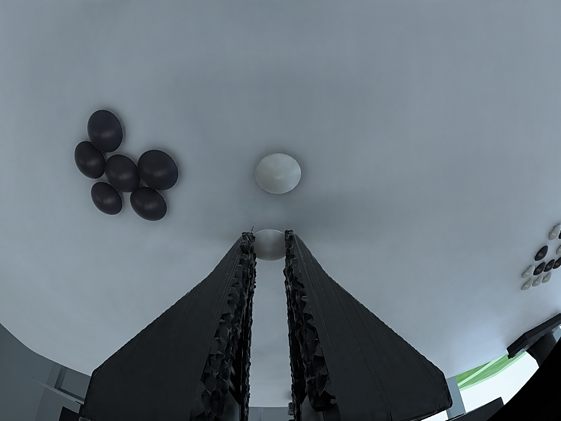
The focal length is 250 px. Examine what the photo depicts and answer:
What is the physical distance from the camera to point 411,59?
0.070 meters

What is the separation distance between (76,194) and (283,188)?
104 mm

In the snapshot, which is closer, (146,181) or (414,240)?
(146,181)

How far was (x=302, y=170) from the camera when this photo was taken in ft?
0.317

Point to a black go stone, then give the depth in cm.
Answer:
(153, 207), 9.9 cm

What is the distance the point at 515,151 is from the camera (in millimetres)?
89

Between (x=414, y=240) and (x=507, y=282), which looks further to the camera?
(x=507, y=282)

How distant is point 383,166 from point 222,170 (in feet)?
0.210

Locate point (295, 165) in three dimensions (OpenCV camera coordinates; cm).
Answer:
(0.5, -1.6, 9.2)

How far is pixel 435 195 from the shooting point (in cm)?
10.4

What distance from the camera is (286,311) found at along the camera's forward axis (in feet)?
0.506

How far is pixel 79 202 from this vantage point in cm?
10.2

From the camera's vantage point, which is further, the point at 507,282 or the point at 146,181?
the point at 507,282

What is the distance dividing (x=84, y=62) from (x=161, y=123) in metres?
0.044

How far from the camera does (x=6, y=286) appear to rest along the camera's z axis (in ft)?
0.541

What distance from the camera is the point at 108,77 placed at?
0.231 feet

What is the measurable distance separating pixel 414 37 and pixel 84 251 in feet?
0.646

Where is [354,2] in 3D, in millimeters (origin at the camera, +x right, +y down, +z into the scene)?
(24, -67, 60)
